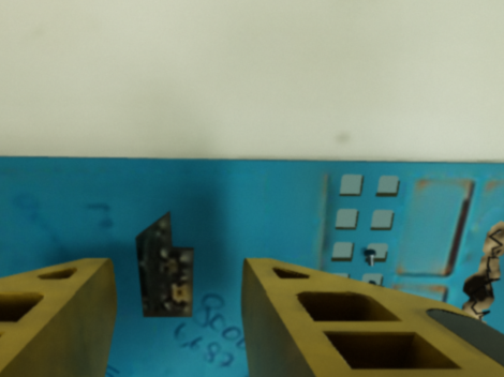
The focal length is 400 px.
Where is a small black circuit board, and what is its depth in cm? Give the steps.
Position in the image: (176, 274)
Edges: (138, 268), (192, 262)
Span in pixels = √((192 - 138)² + (268 - 262)²) = 54 px
Physical span ≈ 1.3 cm
Depth = focal length × physical span / span in pixels = 400 × 1.3 / 54 = 9.6 cm
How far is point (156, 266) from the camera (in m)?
0.096
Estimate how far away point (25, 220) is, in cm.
9.4
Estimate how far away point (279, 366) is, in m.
0.052
